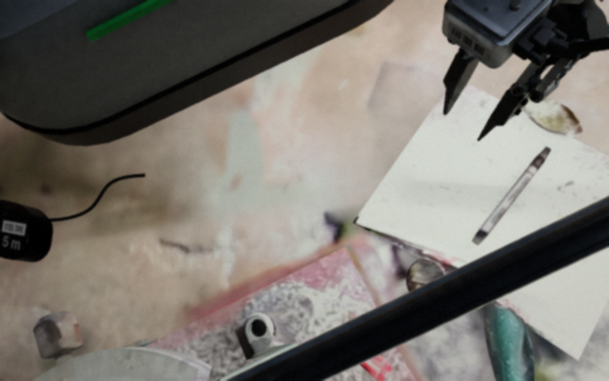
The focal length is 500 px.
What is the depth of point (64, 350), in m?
0.51
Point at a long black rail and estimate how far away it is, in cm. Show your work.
Location: (319, 367)
Edges: (424, 291), (440, 325)
Size in pixels = √((440 - 424)² + (325 - 291)²) = 38 px
True size ≈ 2.8 cm
Depth = focal length × true size / size in pixels = 500 × 2.8 / 38 = 36.8 cm
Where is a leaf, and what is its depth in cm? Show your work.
Location: (559, 120)
Edges: (545, 130), (561, 103)
Size in pixels = √((561 - 545)² + (130 - 103)²) = 31 px
True size ≈ 3.5 cm
Depth = focal length × true size / size in pixels = 500 × 3.5 / 31 = 56.5 cm
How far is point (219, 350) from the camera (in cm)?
54.9
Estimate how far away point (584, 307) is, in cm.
48.2
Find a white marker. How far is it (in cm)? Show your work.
Location: (488, 224)
Edges: (480, 235), (549, 147)
Size in pixels = √((549 - 480)² + (235 - 147)²) = 112 px
True size ≈ 11.6 cm
Depth = focal length × true size / size in pixels = 500 × 11.6 / 112 = 51.8 cm
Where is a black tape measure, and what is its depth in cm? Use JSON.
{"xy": [19, 243], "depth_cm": 61.4}
